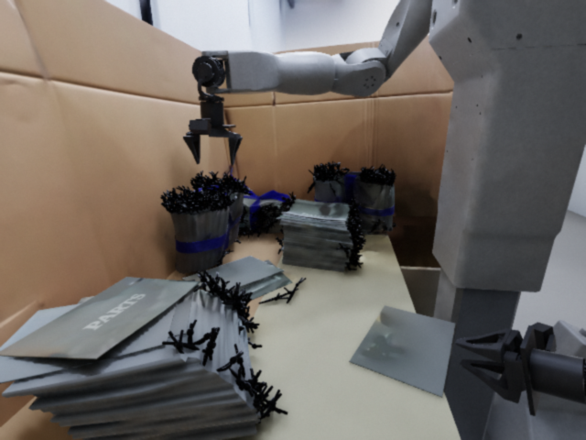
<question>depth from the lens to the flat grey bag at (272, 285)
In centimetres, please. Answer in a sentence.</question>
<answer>The camera is 72.0 cm from the flat grey bag at (272, 285).</answer>
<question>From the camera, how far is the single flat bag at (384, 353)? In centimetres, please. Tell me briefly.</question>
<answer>Depth: 50.5 cm.</answer>
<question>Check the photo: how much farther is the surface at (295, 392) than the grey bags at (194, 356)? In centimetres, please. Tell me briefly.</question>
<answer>Approximately 9.4 cm.</answer>
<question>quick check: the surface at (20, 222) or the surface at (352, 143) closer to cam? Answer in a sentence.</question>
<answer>The surface at (20, 222) is the nearer one.</answer>
